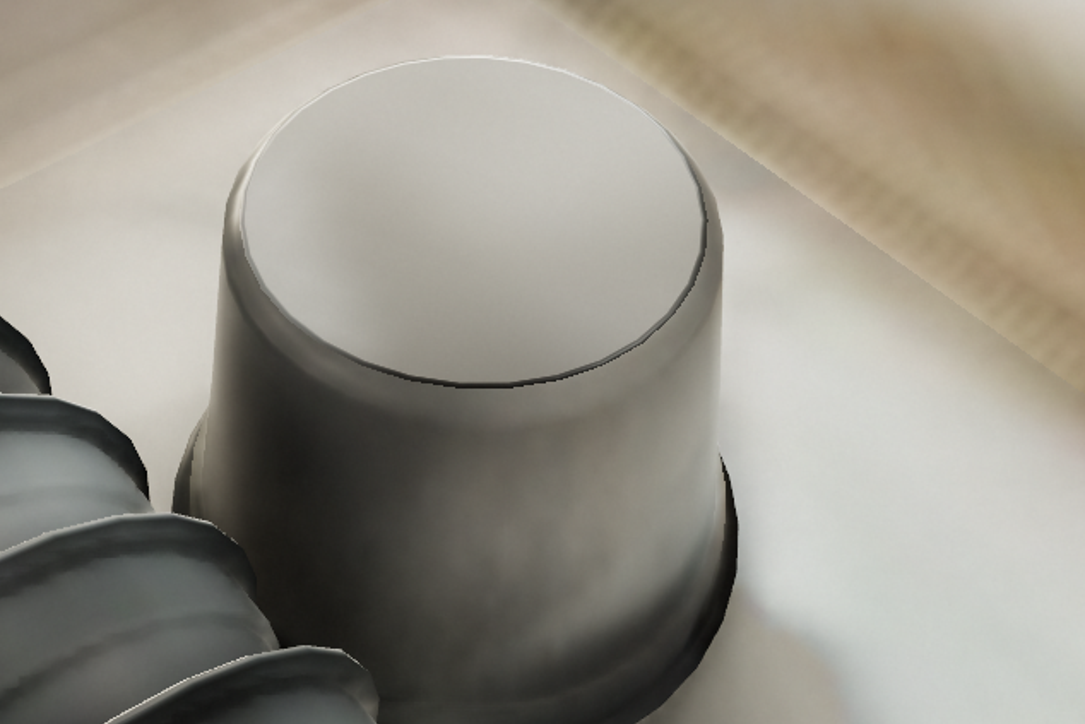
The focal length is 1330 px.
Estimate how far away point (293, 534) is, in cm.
11.6
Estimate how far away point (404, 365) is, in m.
0.10
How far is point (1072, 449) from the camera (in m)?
0.15
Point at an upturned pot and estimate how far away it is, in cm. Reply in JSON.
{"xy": [401, 452], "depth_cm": 10.2}
